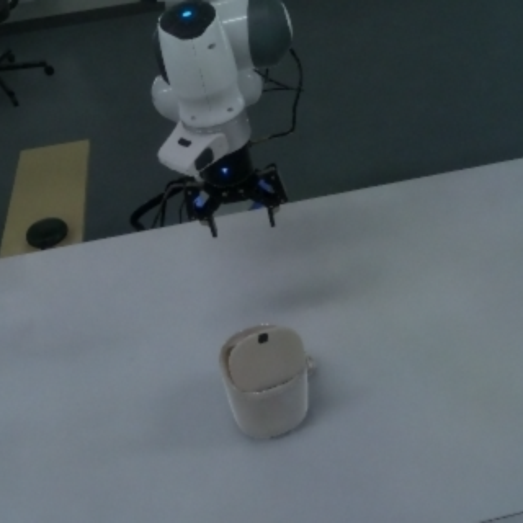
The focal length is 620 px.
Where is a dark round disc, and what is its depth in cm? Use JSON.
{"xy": [56, 234], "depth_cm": 150.9}
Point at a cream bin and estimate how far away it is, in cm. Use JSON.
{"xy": [278, 378], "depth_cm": 93.0}
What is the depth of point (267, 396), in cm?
93.3
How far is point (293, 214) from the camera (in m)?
1.430
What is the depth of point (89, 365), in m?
1.167
